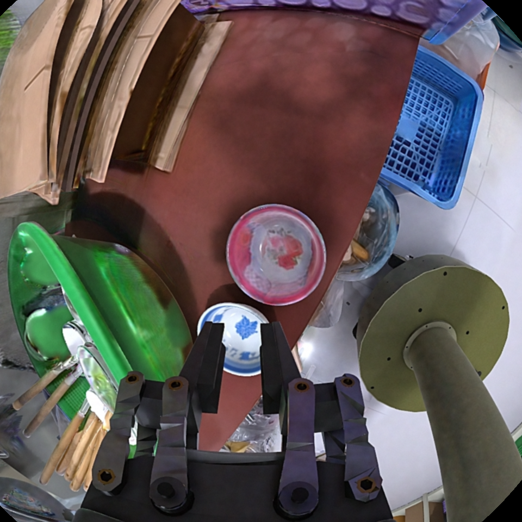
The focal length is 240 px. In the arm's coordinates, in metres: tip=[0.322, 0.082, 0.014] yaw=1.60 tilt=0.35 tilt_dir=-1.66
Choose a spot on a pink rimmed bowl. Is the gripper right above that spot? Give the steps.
Pink rimmed bowl: at (285, 273)
Where the gripper would land: (270, 299)
Error right in the picture ≈ 0.007 m
Error up in the picture ≈ 0.018 m
Picture right, in the arm's axes = (cos(yaw), sin(yaw)) = (cos(1.60), sin(1.60)) = (-0.029, 1.000)
Picture up, in the arm's axes = (-sin(yaw), cos(yaw)) = (-1.000, -0.029)
Move = error right * picture right + error up * picture up = 0.007 * (-0.029, 1.000) + 0.018 * (-1.000, -0.029) = (-0.018, 0.006) m
New position = tip + move = (0.322, 0.082) + (-0.018, 0.006) = (0.304, 0.088) m
Length of the move = sqrt((-0.018)^2 + 0.006^2) = 0.019 m
Lined up (within 0.02 m)? 0.019 < 0.02, so yes
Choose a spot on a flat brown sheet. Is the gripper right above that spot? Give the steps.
Flat brown sheet: at (11, 167)
Where the gripper would land: (270, 299)
Error right in the picture ≈ -0.183 m
Error up in the picture ≈ 0.130 m
Picture right, in the arm's axes = (cos(yaw), sin(yaw)) = (cos(1.60), sin(1.60)) = (-0.029, 1.000)
Picture up, in the arm's axes = (-sin(yaw), cos(yaw)) = (-1.000, -0.029)
Move = error right * picture right + error up * picture up = -0.183 * (-0.029, 1.000) + 0.130 * (-1.000, -0.029) = (-0.125, -0.187) m
New position = tip + move = (0.322, 0.082) + (-0.125, -0.187) = (0.197, -0.105) m
Length of the move = sqrt((-0.125)^2 + (-0.187)^2) = 0.225 m
Lined up (within 0.02 m)? 0.225 >= 0.02, so no
